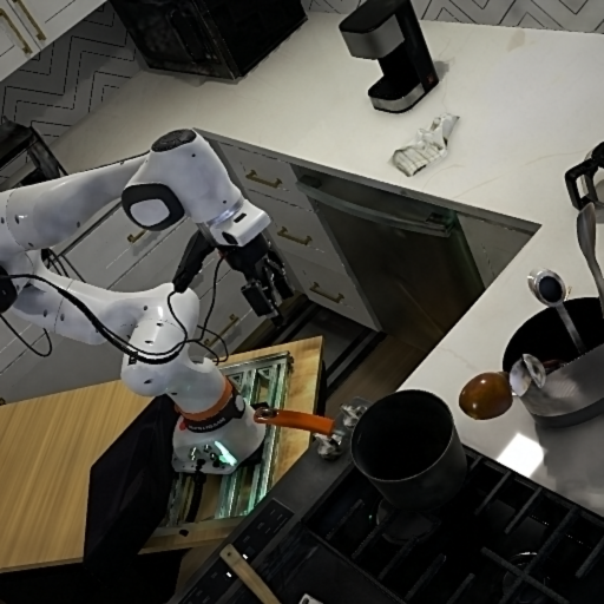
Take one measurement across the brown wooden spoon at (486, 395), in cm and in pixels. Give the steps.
Physical size ≈ 7.6 cm
Opposite edges: (459, 395), (513, 395)
Size in pixels = 513 − 459 = 54 px
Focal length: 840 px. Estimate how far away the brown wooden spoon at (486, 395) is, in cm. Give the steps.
Distance = focal length × physical size ÷ size in pixels = 840 × 7.6 ÷ 54 = 118.2 cm
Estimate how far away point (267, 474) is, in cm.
176.8
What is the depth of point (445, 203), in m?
1.908
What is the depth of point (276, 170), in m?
2.477
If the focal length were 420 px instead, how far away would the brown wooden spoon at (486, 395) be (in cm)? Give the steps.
Distance = focal length × physical size ÷ size in pixels = 420 × 7.6 ÷ 54 = 59.1 cm
